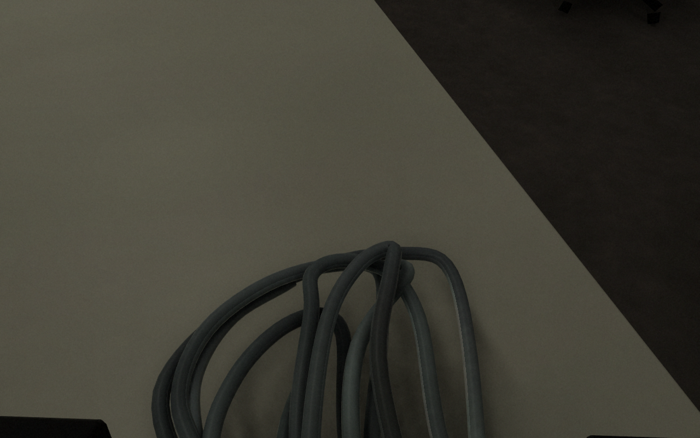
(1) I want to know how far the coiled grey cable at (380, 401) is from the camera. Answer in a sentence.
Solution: The coiled grey cable at (380, 401) sits about 0.157 m away.
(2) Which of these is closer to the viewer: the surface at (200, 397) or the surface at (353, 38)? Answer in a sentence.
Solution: That's the surface at (200, 397).
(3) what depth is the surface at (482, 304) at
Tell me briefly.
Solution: About 0.253 m.
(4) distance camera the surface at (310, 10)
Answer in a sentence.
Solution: It's 0.539 m away.
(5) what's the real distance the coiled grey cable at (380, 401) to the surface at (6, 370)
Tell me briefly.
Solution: roughly 0.204 m
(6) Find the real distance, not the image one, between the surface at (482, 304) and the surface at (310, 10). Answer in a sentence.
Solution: My estimate is 0.420 m.
